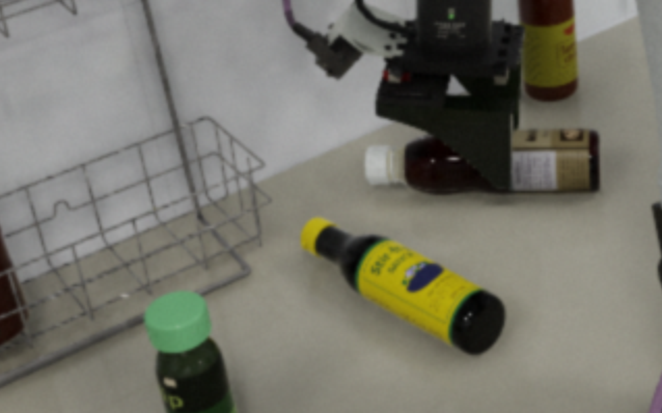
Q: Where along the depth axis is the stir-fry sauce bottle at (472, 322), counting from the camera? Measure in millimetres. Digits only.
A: 840
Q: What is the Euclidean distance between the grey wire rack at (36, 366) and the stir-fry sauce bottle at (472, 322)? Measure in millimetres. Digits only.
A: 312
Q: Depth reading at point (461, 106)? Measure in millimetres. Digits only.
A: 916
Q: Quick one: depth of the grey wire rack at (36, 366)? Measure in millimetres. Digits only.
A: 919
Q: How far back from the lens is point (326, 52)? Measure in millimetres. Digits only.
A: 960
